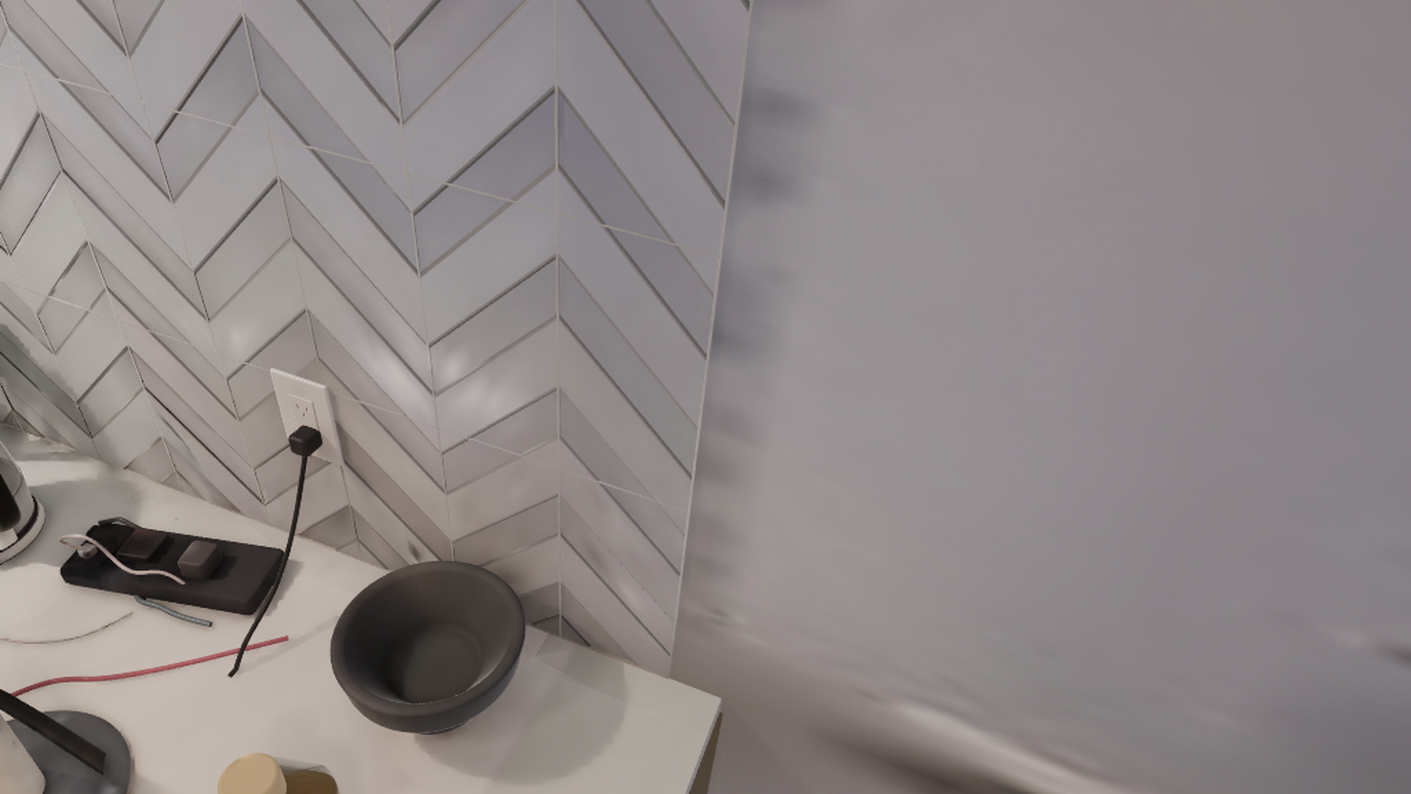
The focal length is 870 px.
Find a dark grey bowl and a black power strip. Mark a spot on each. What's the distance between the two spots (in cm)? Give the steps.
Dark grey bowl: at (414, 645), depth ~ 102.2 cm
Black power strip: at (182, 579), depth ~ 108.7 cm
Offset in the image plane ~ 31.7 cm
Depth offset = 108.7 - 102.2 = 6.5 cm
Total distance = sqrt(offset in the image plane**2 + depth offset**2) = sqrt(31.7**2 + 6.5**2) = 32.4 cm
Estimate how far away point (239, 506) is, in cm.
120.7
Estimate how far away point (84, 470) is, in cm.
125.3
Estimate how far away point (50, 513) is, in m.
1.19
